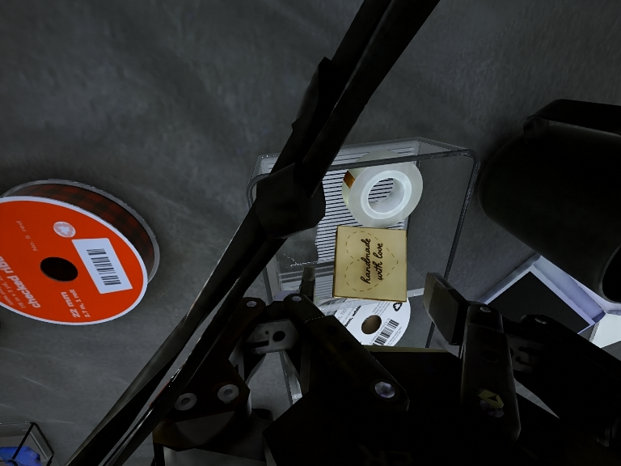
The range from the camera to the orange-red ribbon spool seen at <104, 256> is 172 mm.
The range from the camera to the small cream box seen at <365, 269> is 194 mm.
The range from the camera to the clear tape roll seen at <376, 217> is 198 mm.
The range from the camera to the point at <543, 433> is 66 mm.
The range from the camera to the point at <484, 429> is 61 mm.
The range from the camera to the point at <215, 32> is 145 mm.
